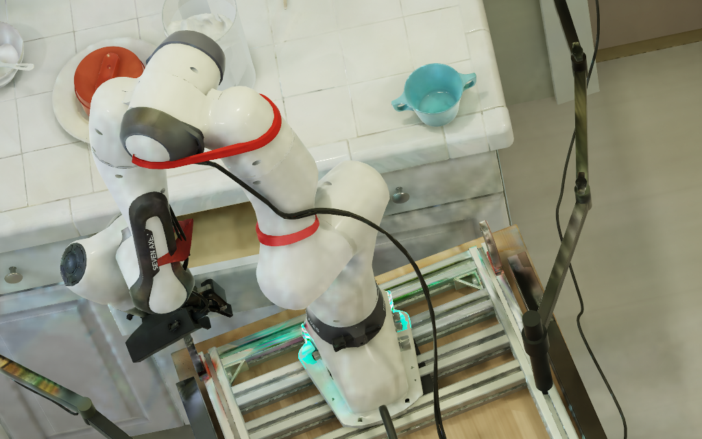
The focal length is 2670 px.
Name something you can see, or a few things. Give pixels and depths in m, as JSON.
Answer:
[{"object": "blue cup", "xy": [429, 89], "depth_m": 4.393}, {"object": "white bowl", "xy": [16, 38], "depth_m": 4.530}]

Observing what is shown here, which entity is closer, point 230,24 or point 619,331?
point 230,24

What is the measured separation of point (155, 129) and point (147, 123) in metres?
0.01

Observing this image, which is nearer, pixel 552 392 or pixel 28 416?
pixel 552 392

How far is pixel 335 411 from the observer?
422.3 cm

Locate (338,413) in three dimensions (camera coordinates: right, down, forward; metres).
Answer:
(-0.020, 0.306, 4.222)

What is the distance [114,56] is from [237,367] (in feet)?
1.85

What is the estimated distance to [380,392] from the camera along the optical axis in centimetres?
418.6

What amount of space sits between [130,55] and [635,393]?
1278 millimetres

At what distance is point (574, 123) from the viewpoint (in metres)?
5.42

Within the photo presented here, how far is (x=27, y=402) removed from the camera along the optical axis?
4938mm

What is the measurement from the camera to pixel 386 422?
4156 millimetres

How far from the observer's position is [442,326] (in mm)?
4282

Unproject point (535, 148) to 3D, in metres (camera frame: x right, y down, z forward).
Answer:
(0.372, -0.144, 5.409)

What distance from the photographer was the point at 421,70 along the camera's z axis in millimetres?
4359

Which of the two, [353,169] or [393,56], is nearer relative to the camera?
[353,169]

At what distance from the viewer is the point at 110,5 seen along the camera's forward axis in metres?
4.59

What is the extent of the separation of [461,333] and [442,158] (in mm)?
299
